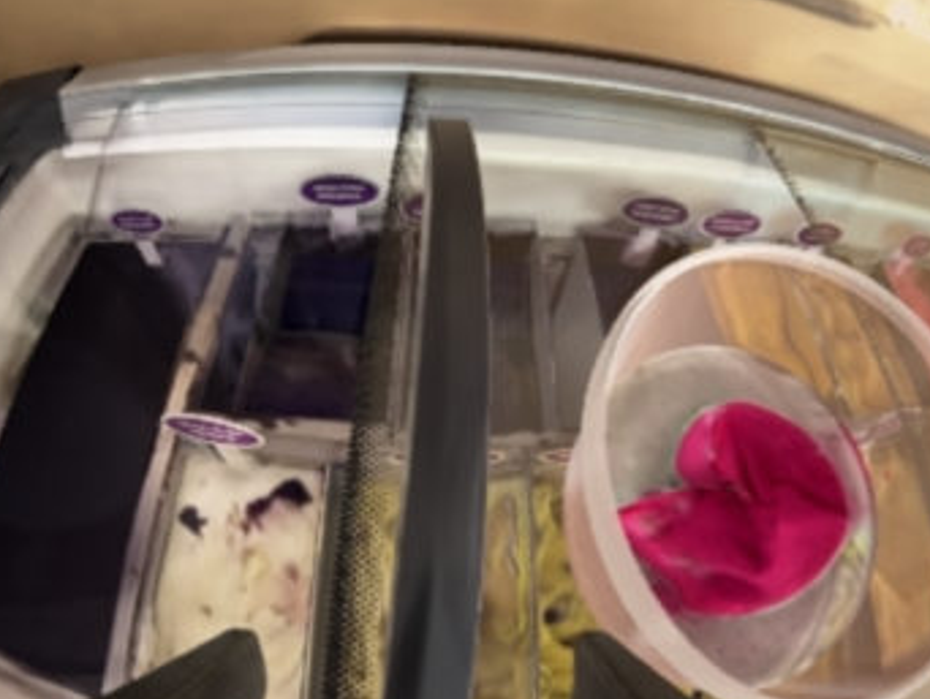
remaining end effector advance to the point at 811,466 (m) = 0.101
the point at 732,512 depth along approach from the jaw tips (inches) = 3.6
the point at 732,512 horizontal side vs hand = right
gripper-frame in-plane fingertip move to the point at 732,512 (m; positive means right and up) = (0.117, -0.033)
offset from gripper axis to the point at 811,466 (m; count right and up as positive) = (0.162, -0.023)
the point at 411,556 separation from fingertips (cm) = 8.1
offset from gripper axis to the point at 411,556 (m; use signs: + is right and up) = (-0.005, -0.030)
